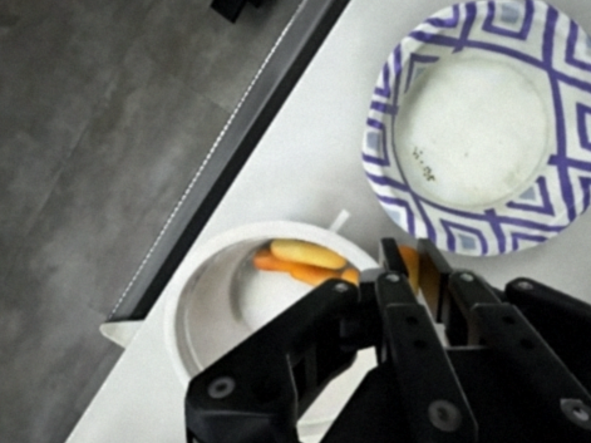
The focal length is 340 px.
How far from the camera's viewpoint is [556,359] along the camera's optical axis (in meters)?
0.07

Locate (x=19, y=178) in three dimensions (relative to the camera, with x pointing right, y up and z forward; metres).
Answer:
(-0.927, 0.175, 1.364)

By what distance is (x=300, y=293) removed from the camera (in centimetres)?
27.7

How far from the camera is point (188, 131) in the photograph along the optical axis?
1.16m

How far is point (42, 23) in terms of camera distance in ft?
3.78

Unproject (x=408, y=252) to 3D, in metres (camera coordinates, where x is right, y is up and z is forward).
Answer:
(0.055, -0.013, 0.154)

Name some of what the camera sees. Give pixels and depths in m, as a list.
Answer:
- patterned bowl (464, 138): 0.209 m

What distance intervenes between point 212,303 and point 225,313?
0.058 ft

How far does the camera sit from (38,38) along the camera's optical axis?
117.2cm

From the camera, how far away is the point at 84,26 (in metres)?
1.12

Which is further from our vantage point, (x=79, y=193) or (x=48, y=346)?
(x=48, y=346)

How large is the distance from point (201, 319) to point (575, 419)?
0.23 meters

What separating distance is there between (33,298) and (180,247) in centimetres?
146.7

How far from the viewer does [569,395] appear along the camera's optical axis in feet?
0.21

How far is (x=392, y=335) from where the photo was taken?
0.09 meters

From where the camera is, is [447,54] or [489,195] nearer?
[447,54]

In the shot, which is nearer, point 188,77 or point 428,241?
point 428,241

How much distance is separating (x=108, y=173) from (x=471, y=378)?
4.547 ft
